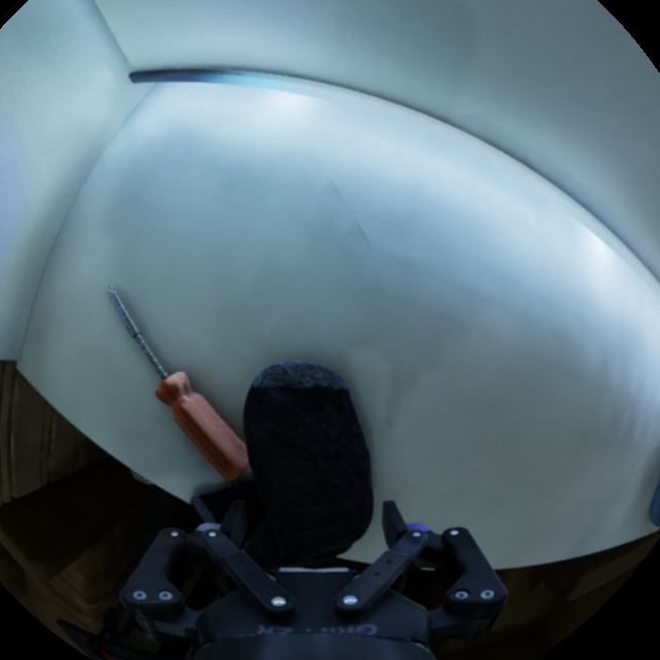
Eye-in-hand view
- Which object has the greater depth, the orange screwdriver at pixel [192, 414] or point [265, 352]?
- Point [265, 352]
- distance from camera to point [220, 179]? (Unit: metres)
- 0.221 m
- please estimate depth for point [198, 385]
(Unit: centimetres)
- 20.9 cm
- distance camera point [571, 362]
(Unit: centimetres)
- 22.7 cm
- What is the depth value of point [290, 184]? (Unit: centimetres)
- 22.3 cm
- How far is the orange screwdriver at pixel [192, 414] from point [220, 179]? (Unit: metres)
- 0.200 m
